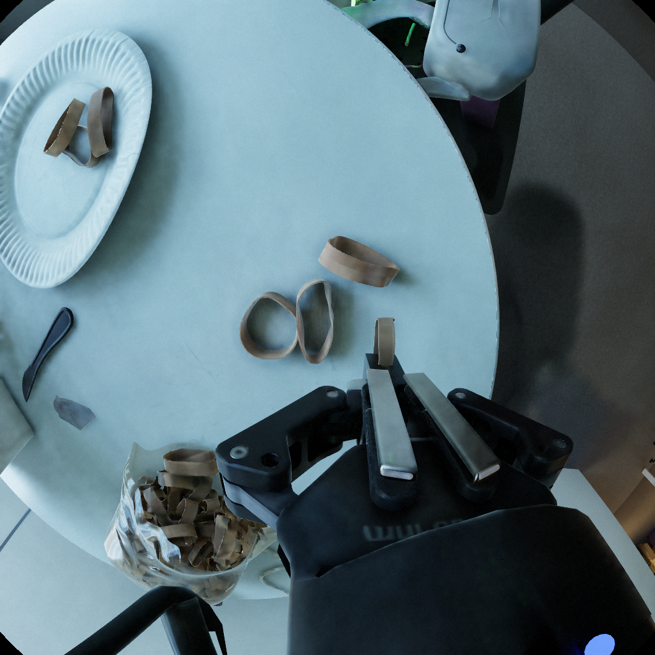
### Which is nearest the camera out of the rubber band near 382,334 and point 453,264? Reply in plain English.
Between the rubber band near 382,334 and point 453,264, the one more in the foreground is the rubber band near 382,334.

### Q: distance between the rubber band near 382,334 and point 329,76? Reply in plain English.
The vector from the rubber band near 382,334 to point 329,76 has a length of 16.5 centimetres.

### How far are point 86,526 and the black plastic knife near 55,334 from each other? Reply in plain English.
Taking depth into account, point 86,526 and the black plastic knife near 55,334 are 38.9 centimetres apart.

